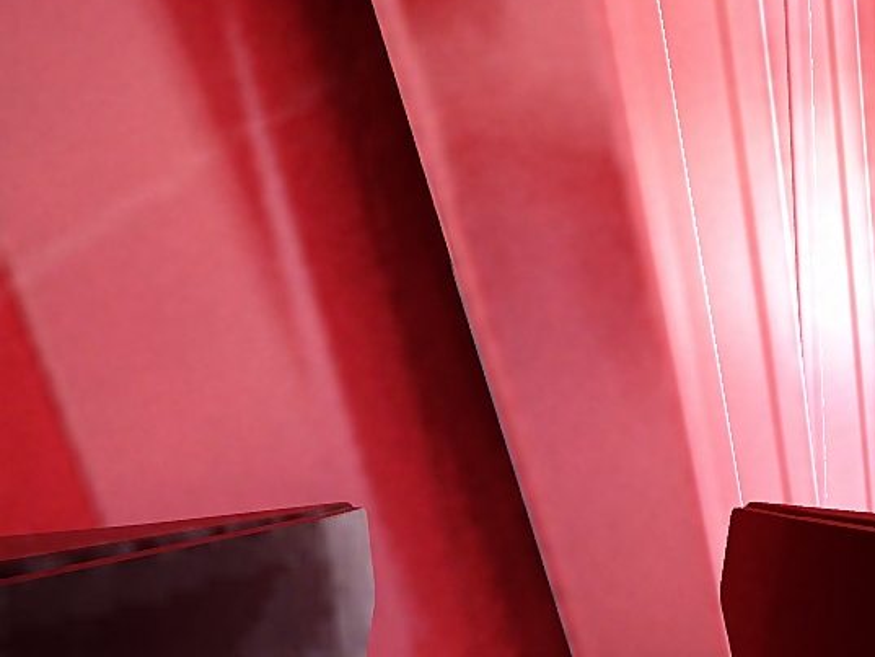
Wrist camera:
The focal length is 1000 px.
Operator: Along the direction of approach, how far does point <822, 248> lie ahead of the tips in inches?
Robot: Approx. 9.1 inches.
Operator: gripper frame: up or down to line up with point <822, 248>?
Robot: In the gripper's frame, pointing straight at point <822, 248> requires the gripper to move down.
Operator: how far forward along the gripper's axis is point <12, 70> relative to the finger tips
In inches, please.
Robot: Point <12, 70> is 2.7 inches ahead.
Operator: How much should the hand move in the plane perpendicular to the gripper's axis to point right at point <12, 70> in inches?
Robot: Move 2.9 inches to the left and 0.8 inches up to align with point <12, 70>.
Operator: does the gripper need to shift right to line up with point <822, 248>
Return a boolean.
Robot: true
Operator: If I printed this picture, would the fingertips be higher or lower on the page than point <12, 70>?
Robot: In the picture, the fingertips appear lower than point <12, 70>.
